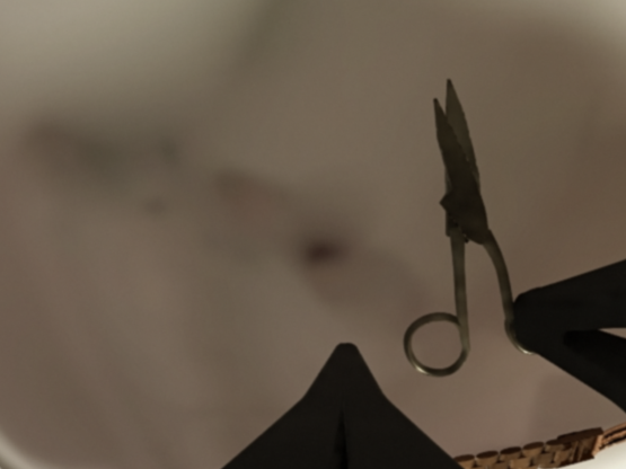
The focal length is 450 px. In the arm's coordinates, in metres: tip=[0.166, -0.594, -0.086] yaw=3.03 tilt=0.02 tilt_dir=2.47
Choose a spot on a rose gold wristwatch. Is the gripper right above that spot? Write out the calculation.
Rose gold wristwatch: at (535, 456)
Going straight down, the gripper lands at: (346, 340)
Offset right in the picture ≈ 0.070 m
Offset up in the picture ≈ -0.061 m
Picture right, in the arm's axes = (cos(yaw), sin(yaw)) = (cos(3.03), sin(3.03)) = (-0.994, 0.111)
Picture up, in the arm's axes = (-sin(yaw), cos(yaw)) = (-0.111, -0.994)
Move = offset right × picture right + offset up × picture up = 0.070 × (-0.994, 0.111) + (-0.061) × (-0.111, -0.994) = (-0.063, 0.068) m
Goal = tip + move = (0.166, -0.594) + (-0.063, 0.068) = (0.103, -0.526) m
Length of the move = √((-0.063)² + 0.068²) = 0.093 m
Lined up (within 0.02 m)? 0.093 ≥ 0.02, so no
